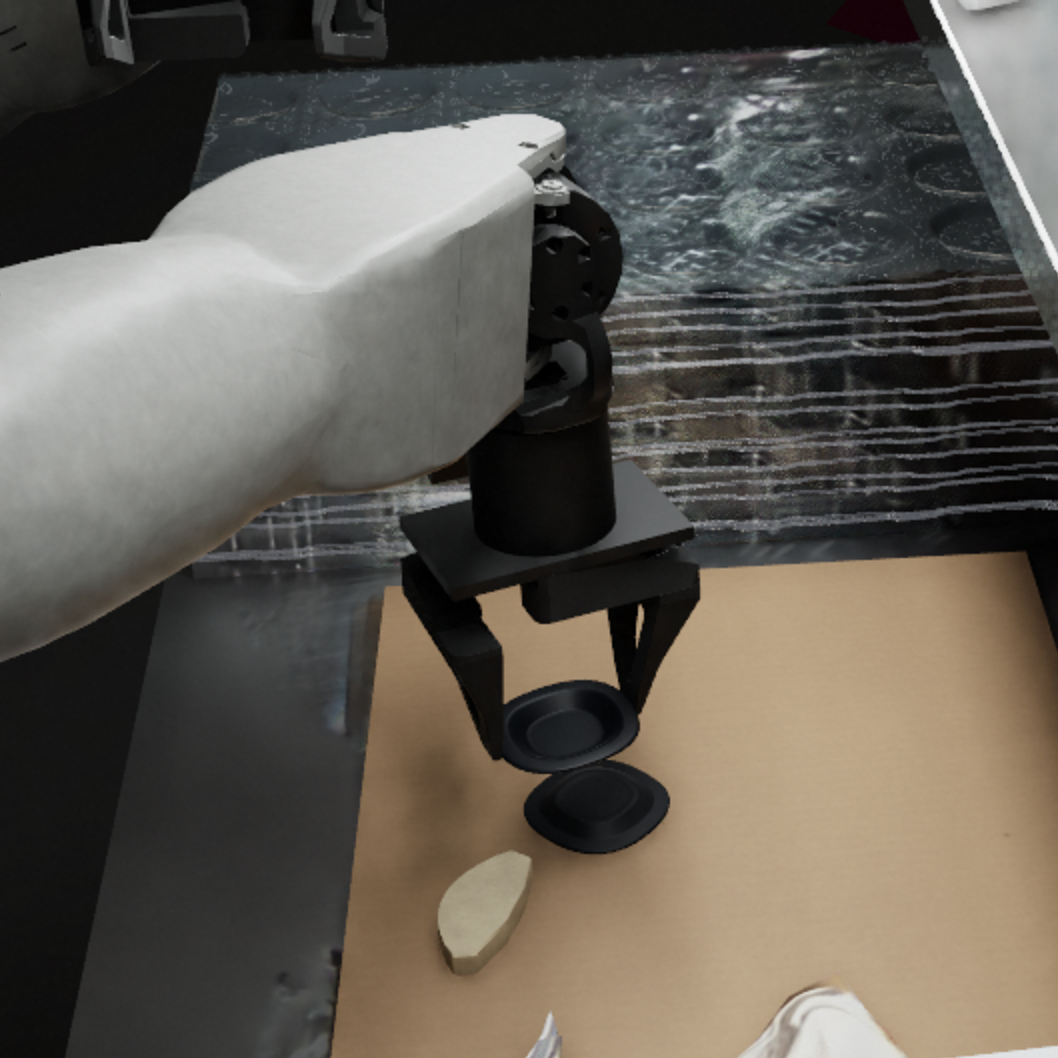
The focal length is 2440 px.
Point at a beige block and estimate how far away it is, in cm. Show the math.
Pixel: (499, 905)
Opposite edges: (446, 893), (515, 927)
Apparent size = sqrt((515 - 446)^2 + (927 - 893)^2) = 77 px
True size: about 3.3 cm
Distance = focal length * true size / apparent size = 2440 * 3.3 / 77 = 104.6 cm
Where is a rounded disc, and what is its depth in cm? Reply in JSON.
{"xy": [577, 709], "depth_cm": 104.8}
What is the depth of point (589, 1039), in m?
0.948
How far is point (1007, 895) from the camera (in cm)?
102.0
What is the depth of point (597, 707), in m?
1.045
